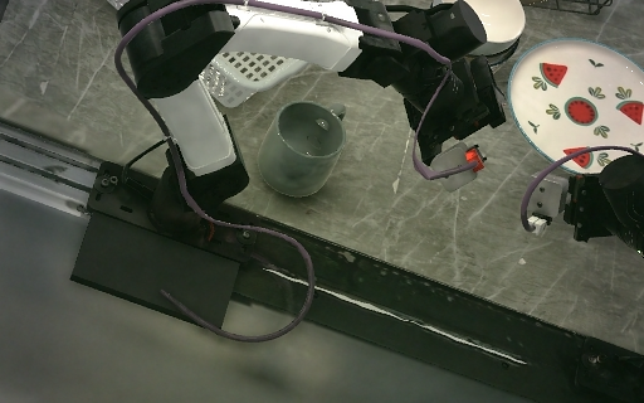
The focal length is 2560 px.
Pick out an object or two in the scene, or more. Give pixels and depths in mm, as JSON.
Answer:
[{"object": "grey green mug", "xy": [291, 139], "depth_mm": 3105}]

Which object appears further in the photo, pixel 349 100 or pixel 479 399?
pixel 349 100

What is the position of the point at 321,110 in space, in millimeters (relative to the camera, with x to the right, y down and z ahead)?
(-1, -109, 3055)

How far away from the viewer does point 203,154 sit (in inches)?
111.74

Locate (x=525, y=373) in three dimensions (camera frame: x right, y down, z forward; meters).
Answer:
(0.240, 0.203, 3.025)

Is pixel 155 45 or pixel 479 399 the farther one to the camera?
pixel 479 399

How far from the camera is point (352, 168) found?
10.251ft

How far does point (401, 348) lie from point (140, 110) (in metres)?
0.428

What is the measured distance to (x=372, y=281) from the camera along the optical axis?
3038 millimetres

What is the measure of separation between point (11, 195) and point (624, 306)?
2.495ft

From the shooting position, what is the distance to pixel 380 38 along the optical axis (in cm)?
275.5

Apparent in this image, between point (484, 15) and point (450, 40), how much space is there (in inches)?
17.13

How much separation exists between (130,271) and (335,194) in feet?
0.992

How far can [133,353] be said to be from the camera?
2.879 metres

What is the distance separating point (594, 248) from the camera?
3.167m

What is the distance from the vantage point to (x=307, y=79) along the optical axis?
3182 millimetres

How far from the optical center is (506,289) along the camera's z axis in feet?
10.140

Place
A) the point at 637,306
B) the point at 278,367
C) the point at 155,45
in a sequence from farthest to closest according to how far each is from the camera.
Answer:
the point at 637,306 > the point at 278,367 > the point at 155,45
